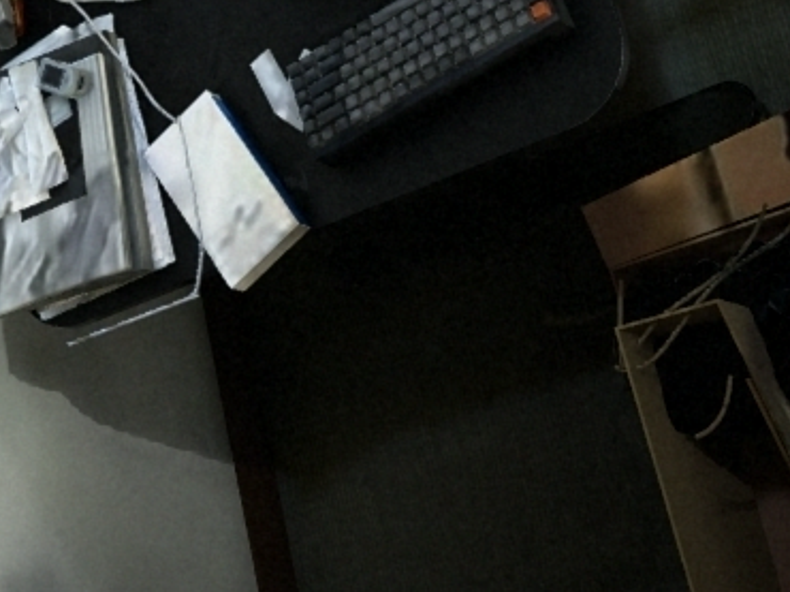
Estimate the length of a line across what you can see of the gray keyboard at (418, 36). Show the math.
Actual size ≈ 12.5 cm
Edge pixels: (397, 0), (454, 99)
Size in the image = √((454 - 397)² + (99 - 0)²) = 114 px
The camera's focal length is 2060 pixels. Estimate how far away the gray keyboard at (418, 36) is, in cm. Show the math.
Depth = focal length · actual size / size in the image = 2060 · 12.5 / 114 = 225.9 cm
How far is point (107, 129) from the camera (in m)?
2.359
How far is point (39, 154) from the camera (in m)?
2.386
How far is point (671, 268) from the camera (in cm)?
265.7
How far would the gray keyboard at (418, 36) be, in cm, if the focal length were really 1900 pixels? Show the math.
Depth = focal length · actual size / size in the image = 1900 · 12.5 / 114 = 208.3 cm
